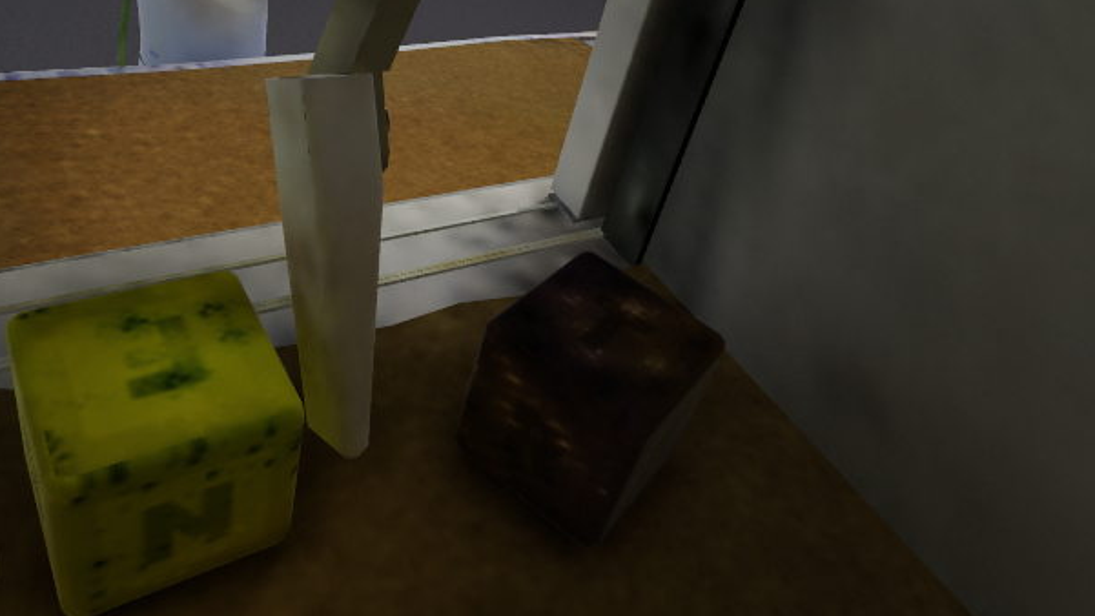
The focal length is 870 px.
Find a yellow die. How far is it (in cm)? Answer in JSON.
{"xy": [148, 396], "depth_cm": 13.1}
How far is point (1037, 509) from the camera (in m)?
0.164
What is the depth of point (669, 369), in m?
0.162
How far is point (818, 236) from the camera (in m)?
0.197
